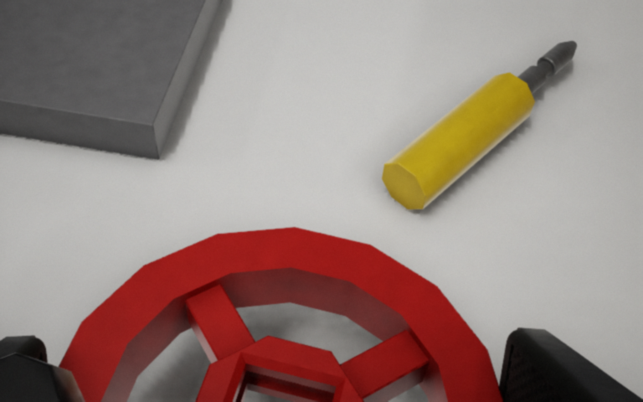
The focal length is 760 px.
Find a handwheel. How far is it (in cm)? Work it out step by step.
Position in the image: (352, 288)
Edges: (252, 231), (252, 391)
Span in pixels = 391 - 231 = 160 px
Physical span: about 2.8 cm
Depth = focal length * physical span / span in pixels = 760 * 2.8 / 160 = 13.3 cm
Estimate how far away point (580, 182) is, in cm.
19.3
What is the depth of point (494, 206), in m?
0.187
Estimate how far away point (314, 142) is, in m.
0.197
